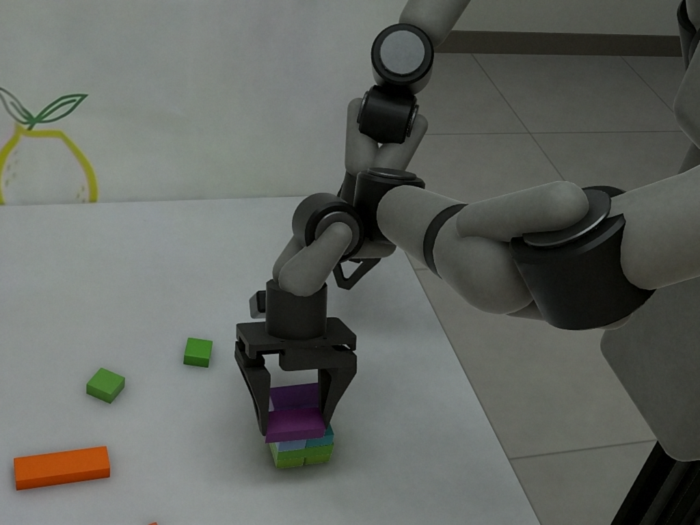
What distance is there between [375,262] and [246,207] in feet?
1.04

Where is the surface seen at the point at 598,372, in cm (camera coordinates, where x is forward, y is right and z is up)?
(232.2, 57.4, -25.5)

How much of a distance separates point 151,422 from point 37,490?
13.5cm

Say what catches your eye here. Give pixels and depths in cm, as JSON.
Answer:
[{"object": "purple block", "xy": [285, 428], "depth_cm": 95.3}, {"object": "orange block", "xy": [83, 463], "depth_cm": 96.2}, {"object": "small green block", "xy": [104, 380], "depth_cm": 104.7}]

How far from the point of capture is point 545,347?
7.736 feet

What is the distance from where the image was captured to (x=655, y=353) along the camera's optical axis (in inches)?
37.86

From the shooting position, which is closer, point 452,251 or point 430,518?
point 452,251

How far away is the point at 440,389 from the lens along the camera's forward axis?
114.4 cm

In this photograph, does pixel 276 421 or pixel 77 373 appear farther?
pixel 77 373

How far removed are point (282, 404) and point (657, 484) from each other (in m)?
0.48

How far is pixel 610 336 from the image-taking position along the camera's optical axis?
103.3 cm

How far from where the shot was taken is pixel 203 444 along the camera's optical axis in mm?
1024

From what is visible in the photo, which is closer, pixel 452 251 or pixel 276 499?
pixel 452 251

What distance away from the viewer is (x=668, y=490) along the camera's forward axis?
1.15 m

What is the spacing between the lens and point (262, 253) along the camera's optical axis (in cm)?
127.4

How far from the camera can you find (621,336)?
3.330ft

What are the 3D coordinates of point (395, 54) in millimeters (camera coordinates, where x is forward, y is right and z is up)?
(1008, 46, 209)

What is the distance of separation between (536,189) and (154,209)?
0.73 metres
